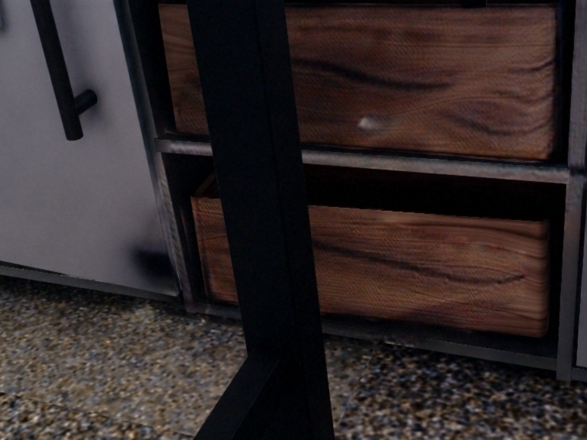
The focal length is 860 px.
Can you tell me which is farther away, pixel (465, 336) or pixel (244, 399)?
Pixel (465, 336)
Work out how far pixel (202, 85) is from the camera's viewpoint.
About 0.413 m
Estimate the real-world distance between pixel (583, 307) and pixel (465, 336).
About 0.108 m
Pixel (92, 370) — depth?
About 0.738 m
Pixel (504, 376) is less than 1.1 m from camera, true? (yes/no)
Yes
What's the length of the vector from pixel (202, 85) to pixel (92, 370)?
About 0.401 m
